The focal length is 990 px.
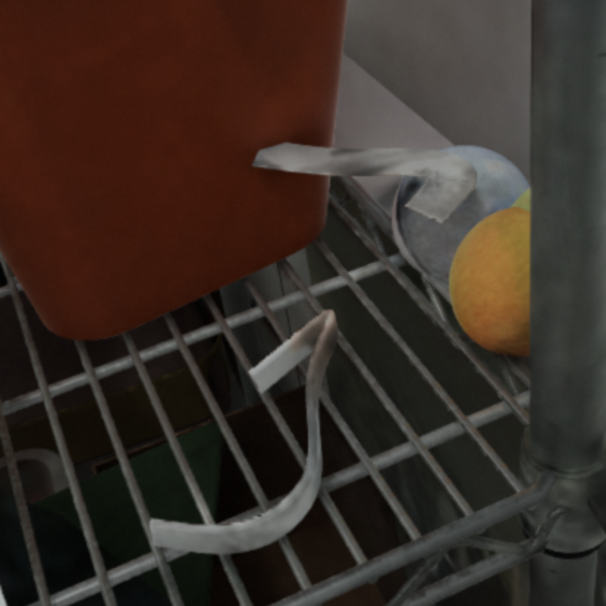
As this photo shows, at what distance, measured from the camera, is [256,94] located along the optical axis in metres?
0.381

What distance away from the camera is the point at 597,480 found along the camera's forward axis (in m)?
0.340

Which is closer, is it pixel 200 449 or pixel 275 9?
pixel 275 9

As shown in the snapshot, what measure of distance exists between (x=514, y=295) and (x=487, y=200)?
0.061 meters

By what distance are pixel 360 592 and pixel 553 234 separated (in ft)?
2.530

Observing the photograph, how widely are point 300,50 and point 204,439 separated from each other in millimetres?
511

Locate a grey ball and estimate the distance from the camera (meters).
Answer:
(427, 200), 0.391 meters

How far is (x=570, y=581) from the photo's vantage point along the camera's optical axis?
0.378m

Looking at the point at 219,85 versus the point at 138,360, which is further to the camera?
the point at 138,360

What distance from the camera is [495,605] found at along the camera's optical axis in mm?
644

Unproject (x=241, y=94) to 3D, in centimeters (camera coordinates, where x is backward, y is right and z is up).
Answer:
(-37.6, -2.4, 8.0)

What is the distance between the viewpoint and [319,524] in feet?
3.470

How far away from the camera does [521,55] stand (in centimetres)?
44.6

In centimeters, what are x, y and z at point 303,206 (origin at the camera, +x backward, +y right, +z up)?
(-43.8, 0.0, 4.3)

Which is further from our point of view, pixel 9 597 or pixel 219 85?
pixel 9 597

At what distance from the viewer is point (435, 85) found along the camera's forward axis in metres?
0.548

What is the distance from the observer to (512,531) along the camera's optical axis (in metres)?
0.564

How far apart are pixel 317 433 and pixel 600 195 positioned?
131 millimetres
